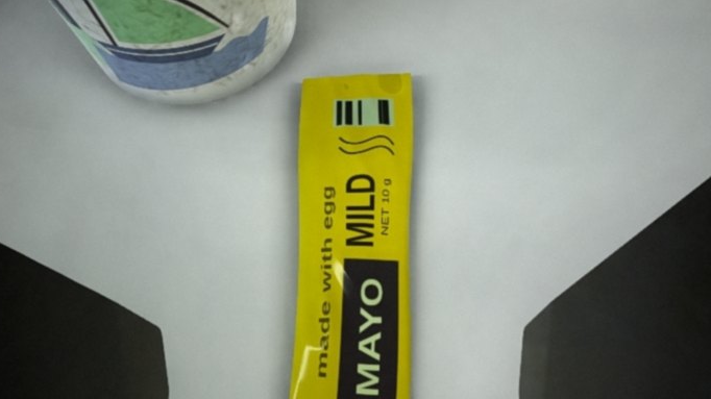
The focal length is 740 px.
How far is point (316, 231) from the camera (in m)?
0.175
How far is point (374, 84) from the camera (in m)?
0.198
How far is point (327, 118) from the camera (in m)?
0.192
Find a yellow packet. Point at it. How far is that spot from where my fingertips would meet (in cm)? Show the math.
Where the fingertips would meet: at (342, 358), depth ≈ 10.3 cm
Yellow packet: at (356, 227), depth ≈ 17.5 cm
Ahead = object depth − fingertip depth = 17.5 − 10.3 = 7.2 cm
Right of the fingertips ≈ -0.1 cm
Down from the fingertips ≈ -1.3 cm
Distance = √(ahead² + right² + down²) = √(7.2² + (-0.1)² + (-1.3)²) = 7.3 cm
